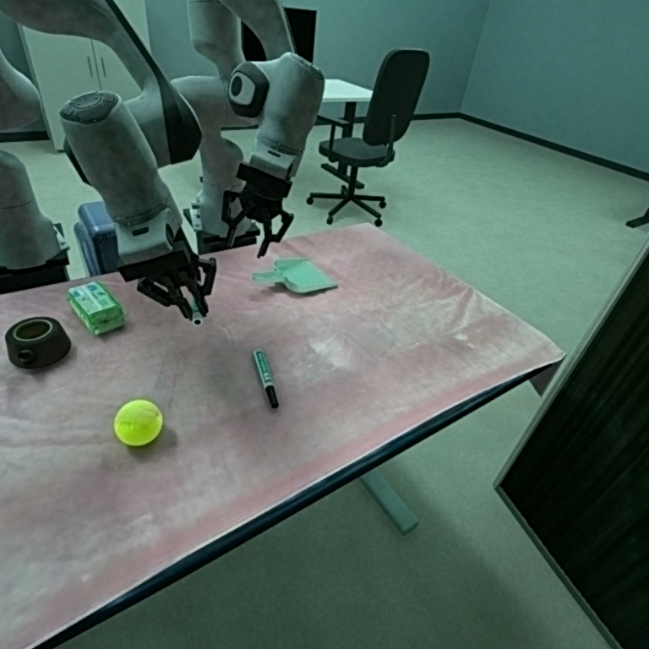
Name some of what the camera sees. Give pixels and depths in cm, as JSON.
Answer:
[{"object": "green dustpan", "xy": [302, 280], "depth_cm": 107.4}, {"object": "black pot", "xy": [23, 349], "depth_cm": 72.2}, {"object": "yellow ball", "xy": [134, 414], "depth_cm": 61.9}]

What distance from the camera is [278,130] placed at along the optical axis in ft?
2.293

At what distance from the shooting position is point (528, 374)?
0.890 meters

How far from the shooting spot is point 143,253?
539 mm

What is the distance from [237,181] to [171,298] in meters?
0.555

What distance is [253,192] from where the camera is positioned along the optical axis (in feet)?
2.470

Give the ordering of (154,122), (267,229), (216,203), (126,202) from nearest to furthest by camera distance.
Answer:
1. (126,202)
2. (154,122)
3. (267,229)
4. (216,203)

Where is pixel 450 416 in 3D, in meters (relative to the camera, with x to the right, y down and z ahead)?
(0.229, 0.167, 0.772)

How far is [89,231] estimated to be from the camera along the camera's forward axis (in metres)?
1.128

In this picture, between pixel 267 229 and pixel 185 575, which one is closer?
pixel 185 575

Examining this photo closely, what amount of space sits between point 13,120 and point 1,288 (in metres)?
0.371

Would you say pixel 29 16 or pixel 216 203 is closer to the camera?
pixel 29 16

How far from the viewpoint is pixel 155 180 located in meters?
0.553

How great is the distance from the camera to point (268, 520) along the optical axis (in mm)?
588

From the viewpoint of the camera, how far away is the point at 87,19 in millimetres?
562

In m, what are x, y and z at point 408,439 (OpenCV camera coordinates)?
(0.142, 0.194, 0.721)

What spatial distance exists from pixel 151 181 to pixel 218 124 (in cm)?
56.7

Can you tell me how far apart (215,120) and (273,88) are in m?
0.388
